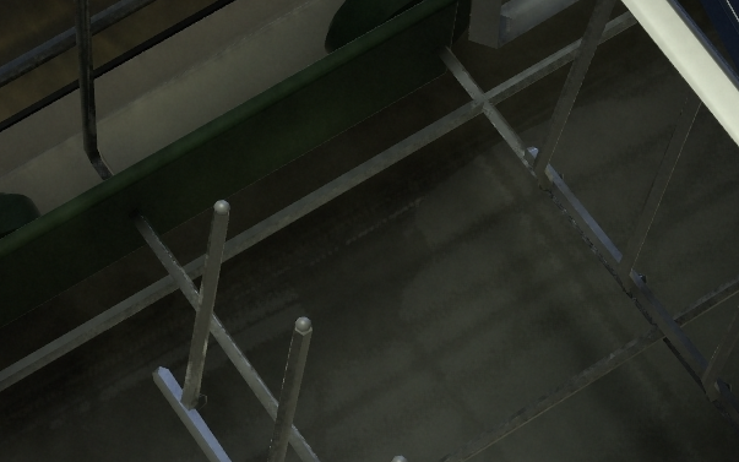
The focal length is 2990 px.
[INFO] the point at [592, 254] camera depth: 735 millimeters.
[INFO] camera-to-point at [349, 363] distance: 716 millimeters.
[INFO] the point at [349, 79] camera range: 661 millimeters.
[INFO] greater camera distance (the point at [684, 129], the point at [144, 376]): The point at [144, 376].
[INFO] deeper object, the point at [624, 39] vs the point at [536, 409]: The point at [624, 39].
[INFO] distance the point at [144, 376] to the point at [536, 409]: 117 millimeters.
